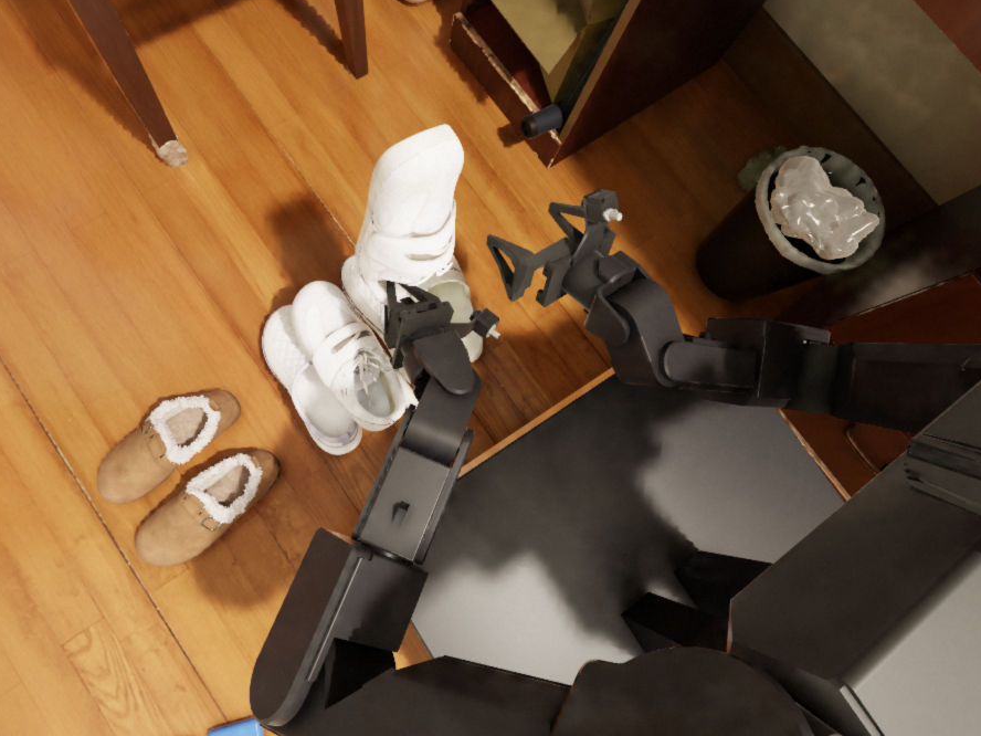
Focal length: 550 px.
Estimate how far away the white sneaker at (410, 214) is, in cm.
59.3
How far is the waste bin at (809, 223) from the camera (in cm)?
94.1
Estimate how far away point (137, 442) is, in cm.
86.3
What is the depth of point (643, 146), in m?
1.189
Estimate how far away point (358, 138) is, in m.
1.101
